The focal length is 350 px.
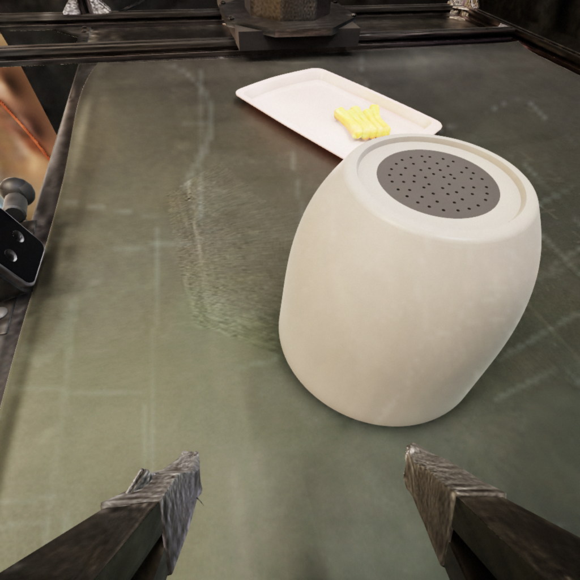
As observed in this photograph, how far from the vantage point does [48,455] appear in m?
0.17

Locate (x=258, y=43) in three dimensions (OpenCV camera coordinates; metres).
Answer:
(-0.045, -0.356, 0.500)

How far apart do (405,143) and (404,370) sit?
10.1 centimetres

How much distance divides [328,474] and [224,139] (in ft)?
1.10

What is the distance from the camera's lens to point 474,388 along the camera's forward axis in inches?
7.88

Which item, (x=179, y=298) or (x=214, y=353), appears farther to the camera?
(x=179, y=298)

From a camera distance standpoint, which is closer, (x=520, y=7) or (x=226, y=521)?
(x=226, y=521)

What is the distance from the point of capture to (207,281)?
0.24 metres

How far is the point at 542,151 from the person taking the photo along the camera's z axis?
380 mm

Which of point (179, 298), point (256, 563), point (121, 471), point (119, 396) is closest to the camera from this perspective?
point (256, 563)

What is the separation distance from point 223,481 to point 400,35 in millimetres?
697

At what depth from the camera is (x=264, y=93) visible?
0.44m

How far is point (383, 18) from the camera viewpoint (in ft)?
2.30

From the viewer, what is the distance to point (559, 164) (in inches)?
14.32

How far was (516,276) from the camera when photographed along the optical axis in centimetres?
12.5

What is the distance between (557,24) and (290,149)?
0.60m

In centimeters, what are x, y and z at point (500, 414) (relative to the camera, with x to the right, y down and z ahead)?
(11.7, 6.9, 19.1)
